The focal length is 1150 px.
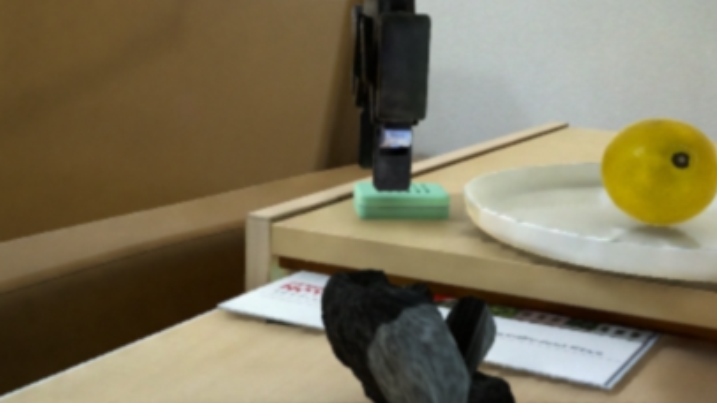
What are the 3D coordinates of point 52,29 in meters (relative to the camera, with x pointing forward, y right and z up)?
(1.342, -0.352, 0.198)

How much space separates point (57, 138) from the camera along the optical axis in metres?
1.30

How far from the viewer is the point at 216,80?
3.986 feet

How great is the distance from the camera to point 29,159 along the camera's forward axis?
1315 millimetres

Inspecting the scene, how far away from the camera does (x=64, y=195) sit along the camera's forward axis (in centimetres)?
128.2

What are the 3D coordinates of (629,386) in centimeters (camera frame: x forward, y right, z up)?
(53.1, 12.6, -8.6)

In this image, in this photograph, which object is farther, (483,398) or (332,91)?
(332,91)

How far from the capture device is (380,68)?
0.63 meters

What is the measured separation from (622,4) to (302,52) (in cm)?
38.4

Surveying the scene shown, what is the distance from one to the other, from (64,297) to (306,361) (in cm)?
20.0

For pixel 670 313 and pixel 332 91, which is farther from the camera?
pixel 332 91

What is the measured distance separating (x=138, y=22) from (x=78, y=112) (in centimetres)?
12.1

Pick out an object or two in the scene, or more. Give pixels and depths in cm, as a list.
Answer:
- white printed paper (594,350): 56.4 cm
- mint-green rounded block (392,205): 70.1 cm
- black sock (451,400): 37.1 cm

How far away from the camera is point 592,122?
1334 mm

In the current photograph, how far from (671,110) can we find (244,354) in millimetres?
850

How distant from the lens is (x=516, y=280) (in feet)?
2.02

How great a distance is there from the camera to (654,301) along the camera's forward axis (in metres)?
0.58

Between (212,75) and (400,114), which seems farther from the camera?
(212,75)
